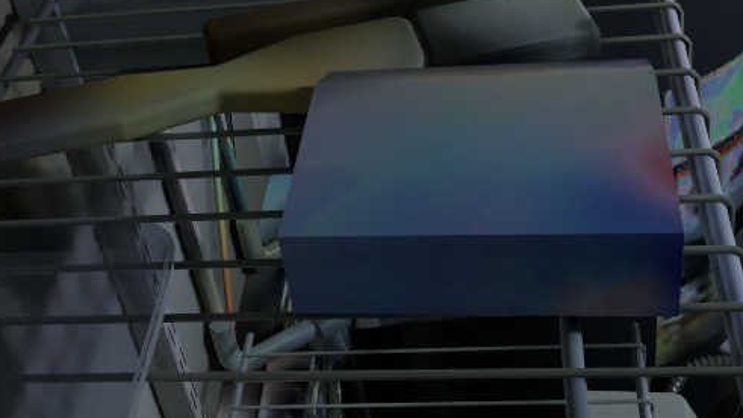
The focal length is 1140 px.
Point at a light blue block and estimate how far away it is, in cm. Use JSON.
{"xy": [478, 156], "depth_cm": 36.7}
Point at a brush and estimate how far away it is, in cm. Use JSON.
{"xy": [37, 134], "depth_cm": 45.6}
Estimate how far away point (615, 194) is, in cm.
34.2
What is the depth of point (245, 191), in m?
1.079
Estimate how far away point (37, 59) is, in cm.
62.2
